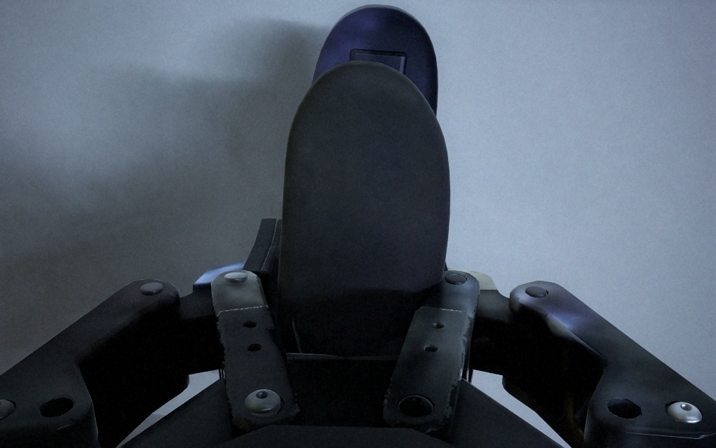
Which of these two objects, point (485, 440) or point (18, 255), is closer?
point (485, 440)

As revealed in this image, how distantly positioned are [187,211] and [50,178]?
5.1cm

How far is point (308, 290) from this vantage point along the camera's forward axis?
0.542ft

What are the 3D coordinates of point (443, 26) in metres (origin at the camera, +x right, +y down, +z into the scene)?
(0.029, -0.067, 0.241)

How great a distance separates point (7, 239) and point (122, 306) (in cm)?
14.2

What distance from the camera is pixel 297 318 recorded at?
169mm

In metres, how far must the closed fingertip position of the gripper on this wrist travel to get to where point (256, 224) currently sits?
0.064

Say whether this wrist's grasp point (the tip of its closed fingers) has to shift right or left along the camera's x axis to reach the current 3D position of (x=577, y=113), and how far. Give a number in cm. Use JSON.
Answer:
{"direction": "right", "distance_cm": 8.1}

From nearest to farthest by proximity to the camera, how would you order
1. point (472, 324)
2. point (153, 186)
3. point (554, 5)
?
1. point (472, 324)
2. point (554, 5)
3. point (153, 186)

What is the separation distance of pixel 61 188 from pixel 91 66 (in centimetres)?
4.9

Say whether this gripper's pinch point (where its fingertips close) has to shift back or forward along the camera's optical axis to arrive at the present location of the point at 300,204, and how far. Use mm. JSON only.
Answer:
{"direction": "back", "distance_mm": 61}

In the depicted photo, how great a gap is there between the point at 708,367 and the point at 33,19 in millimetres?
292

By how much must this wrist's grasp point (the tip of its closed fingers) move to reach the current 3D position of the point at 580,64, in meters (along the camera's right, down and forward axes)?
(0.080, -0.063, 0.028)

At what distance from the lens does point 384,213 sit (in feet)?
0.523

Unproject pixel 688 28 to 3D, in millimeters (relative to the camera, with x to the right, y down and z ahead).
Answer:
(112, -66, 241)

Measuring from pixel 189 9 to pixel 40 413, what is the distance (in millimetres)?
156

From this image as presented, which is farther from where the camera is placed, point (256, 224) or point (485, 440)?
point (256, 224)

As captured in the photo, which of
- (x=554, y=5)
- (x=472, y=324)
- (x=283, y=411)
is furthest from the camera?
(x=554, y=5)

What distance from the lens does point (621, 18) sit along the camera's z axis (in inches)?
9.43

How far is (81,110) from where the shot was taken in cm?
25.3

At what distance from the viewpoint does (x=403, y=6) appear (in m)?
0.238

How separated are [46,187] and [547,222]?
0.189 metres

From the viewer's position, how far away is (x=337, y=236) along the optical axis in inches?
6.31

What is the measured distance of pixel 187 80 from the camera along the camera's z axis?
24.8 cm

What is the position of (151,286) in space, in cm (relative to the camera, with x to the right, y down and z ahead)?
(-4.8, 1.5, 16.4)

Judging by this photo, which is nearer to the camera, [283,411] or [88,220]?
[283,411]

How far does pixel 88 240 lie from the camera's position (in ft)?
0.895
